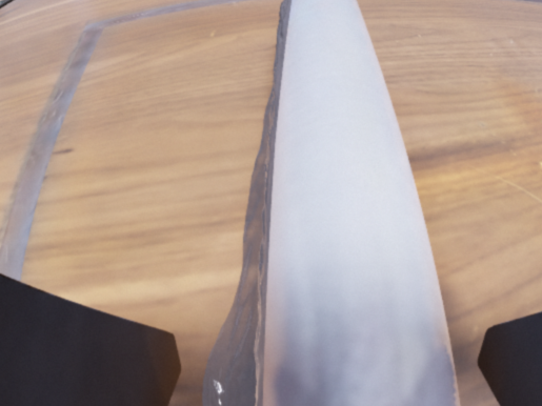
<question>Which has the larger distance to the camera, the point at (31, 260) or the point at (361, 262)? Tell me briefly.</question>
<answer>The point at (31, 260), I'd say.</answer>
<question>Measure the straight-line distance from the point at (226, 268) to the point at (361, 262). A rough figure will do. Tell me briefly.</question>
<answer>Looks like 6 centimetres.</answer>
<question>What's the range from the camera to the point at (487, 160)? A rough figure will do. Tell me briefly.</question>
<answer>15 centimetres from the camera.</answer>
<question>I'd like the distance from the camera to the point at (319, 382). A rough figure will do. Tell me briefly.</question>
<answer>About 6 centimetres.</answer>
<question>How much extra distance from the camera does the point at (402, 19) have compared with the point at (226, 268)? A rough figure will do. Tell me briefly.</question>
<answer>It's 12 centimetres deeper.</answer>
<question>How far into the scene is the point at (175, 303), counting from the camera? A rough figure will do. Tell me briefly.</question>
<answer>About 12 centimetres from the camera.</answer>
<question>Straight-line distance, the point at (31, 260) to the point at (319, 382)? A rough figure will do. Tell me briefly.</question>
<answer>Estimated: 13 centimetres.</answer>
